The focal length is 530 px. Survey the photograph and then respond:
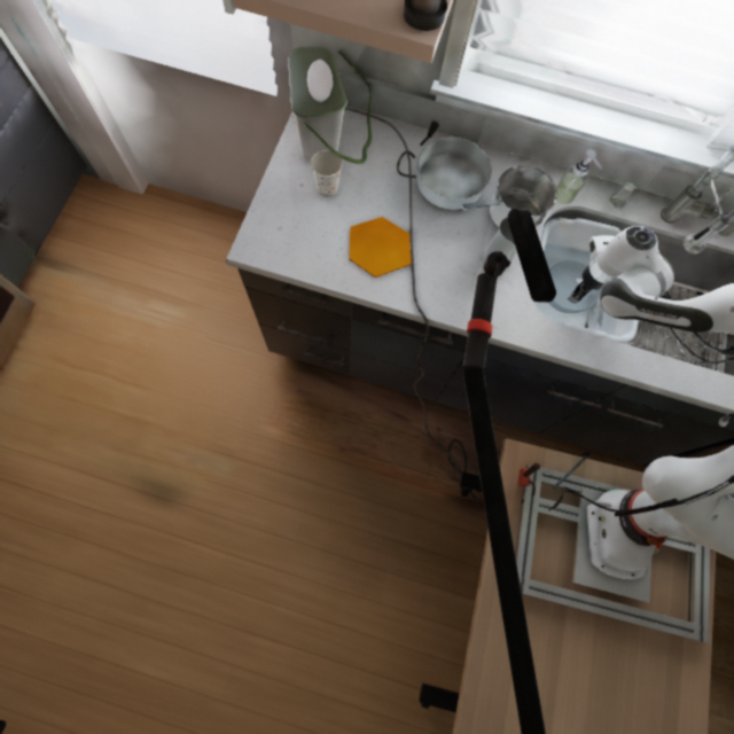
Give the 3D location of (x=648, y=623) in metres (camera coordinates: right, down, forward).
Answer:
(0.732, 0.666, 1.382)

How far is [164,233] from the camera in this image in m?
2.543

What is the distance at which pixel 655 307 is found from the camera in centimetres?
117.7

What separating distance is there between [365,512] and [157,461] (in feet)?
2.904

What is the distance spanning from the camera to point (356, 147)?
5.388 ft

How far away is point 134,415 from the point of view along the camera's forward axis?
2.261 m

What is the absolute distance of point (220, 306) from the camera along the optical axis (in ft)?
7.996

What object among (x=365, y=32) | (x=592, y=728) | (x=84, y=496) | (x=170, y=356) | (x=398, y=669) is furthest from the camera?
(x=170, y=356)

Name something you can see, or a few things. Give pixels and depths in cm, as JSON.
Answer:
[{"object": "pan", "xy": [453, 166], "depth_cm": 163.2}, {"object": "metal pot", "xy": [520, 184], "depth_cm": 158.4}, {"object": "drawer", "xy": [293, 313], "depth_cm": 178.6}]

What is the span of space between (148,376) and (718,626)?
2.552 meters

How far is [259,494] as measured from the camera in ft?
7.161

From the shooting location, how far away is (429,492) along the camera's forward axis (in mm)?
2217

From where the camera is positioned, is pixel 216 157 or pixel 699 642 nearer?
pixel 699 642

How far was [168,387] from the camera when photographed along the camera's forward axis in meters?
2.307

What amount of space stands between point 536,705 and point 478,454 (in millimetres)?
379

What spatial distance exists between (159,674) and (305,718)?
22.06 inches

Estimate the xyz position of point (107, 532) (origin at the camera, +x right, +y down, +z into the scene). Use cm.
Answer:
(-103.1, 65.8, 211.0)

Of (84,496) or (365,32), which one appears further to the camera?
(84,496)
